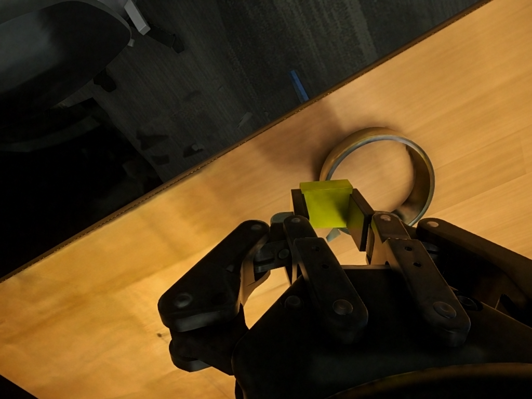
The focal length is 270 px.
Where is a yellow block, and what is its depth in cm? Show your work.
Pixel: (318, 197)
Edge pixels: (325, 180), (329, 227)
Apparent size = √((329 − 325)² + (227 − 180)²) = 47 px
Real size ≈ 2.9 cm
Depth = focal length × real size / apparent size = 270 × 2.9 / 47 = 16.7 cm
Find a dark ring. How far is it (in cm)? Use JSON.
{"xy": [417, 198], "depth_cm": 22.1}
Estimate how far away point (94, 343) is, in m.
0.320
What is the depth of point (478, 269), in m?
0.100
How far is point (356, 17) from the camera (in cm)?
91.6
